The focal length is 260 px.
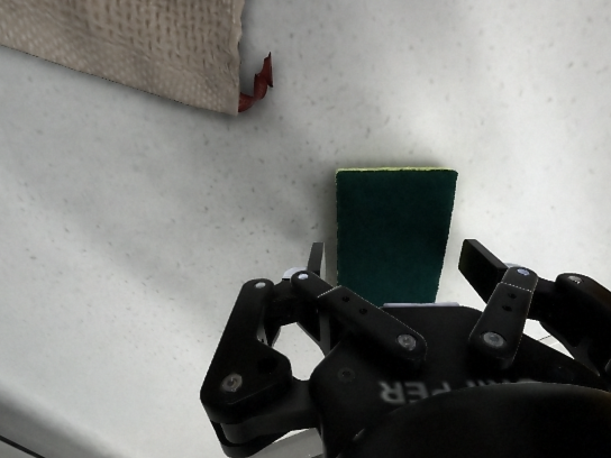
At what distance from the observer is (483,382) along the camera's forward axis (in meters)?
0.061

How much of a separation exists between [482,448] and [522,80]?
7.08 inches

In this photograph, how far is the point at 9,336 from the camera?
9.79 inches

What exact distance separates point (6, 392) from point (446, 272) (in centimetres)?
42.4

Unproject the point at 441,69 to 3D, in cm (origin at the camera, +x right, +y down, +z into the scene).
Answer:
(7.6, -8.5, 13.8)

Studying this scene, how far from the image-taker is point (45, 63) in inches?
6.58

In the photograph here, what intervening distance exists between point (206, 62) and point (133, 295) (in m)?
0.175

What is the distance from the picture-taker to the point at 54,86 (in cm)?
17.1

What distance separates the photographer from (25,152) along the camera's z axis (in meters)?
0.187

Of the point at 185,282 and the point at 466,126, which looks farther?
the point at 185,282

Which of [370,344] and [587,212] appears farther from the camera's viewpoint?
[587,212]

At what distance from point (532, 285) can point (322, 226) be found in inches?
4.70

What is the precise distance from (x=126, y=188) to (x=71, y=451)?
0.342 m

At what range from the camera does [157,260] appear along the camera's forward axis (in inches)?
8.02

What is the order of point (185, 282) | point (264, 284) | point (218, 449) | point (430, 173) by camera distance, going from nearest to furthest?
point (264, 284)
point (430, 173)
point (185, 282)
point (218, 449)

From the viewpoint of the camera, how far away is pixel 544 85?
13.2cm

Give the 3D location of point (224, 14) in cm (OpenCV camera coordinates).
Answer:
(-3.6, -10.3, 14.3)

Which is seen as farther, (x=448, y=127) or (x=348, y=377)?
(x=448, y=127)

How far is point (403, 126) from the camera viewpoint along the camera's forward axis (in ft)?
0.491

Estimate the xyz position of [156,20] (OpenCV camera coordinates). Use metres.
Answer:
(-0.069, -0.100, 0.149)

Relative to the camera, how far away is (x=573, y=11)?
0.121m

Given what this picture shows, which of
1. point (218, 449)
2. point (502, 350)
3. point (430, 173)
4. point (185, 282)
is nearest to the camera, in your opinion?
point (502, 350)

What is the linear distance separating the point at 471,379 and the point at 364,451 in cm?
4.2
